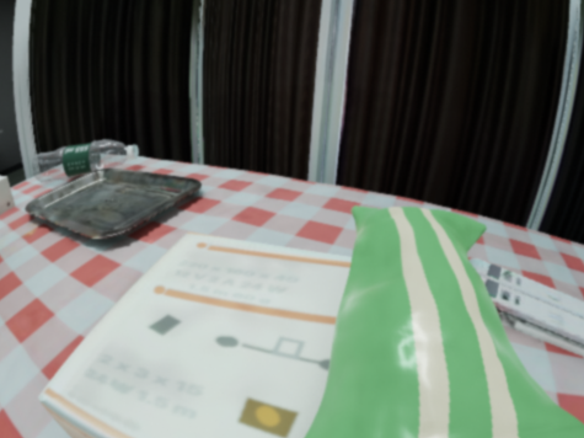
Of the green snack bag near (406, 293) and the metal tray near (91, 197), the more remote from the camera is the metal tray.
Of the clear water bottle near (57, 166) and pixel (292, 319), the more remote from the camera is the clear water bottle near (57, 166).
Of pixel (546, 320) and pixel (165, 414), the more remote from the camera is pixel (546, 320).
